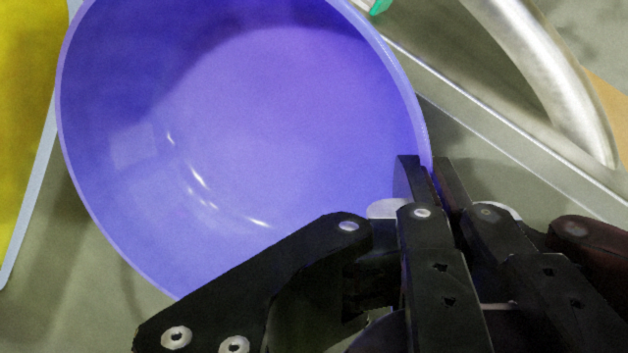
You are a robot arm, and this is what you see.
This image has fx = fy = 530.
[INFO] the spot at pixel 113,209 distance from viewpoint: 0.219 m
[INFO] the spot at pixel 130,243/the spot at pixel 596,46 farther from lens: the spot at pixel 596,46
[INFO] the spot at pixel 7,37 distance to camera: 0.186 m
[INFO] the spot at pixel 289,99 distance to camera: 0.212 m
